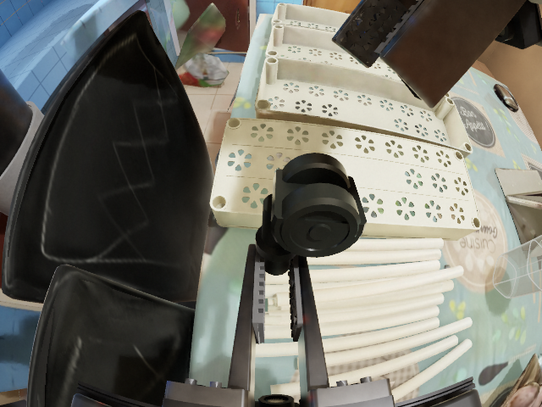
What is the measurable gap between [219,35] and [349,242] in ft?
5.029

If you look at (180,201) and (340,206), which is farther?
(180,201)

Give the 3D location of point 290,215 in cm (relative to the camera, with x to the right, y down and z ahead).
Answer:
(0.6, 0.4, 7.5)

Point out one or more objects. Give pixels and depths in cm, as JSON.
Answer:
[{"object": "black caster wheel", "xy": [291, 222], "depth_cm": 7.7}, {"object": "cream tube", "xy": [418, 325], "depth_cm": 24.2}]

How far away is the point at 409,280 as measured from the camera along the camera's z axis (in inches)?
9.83

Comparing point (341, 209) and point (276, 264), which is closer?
point (341, 209)

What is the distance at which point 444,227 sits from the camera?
257 millimetres

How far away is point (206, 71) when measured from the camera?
1280 mm

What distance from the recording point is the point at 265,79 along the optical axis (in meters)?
0.389

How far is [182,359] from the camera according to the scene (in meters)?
0.245

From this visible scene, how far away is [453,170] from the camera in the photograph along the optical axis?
29.4cm

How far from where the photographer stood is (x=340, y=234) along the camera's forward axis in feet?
0.266

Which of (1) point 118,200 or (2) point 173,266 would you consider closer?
(1) point 118,200

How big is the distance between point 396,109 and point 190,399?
1.576 feet

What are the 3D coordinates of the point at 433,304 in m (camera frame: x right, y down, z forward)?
(0.206, 0.128, 0.253)

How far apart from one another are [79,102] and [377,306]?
1.347ft

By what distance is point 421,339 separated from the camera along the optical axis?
233 mm

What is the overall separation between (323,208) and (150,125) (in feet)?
1.156
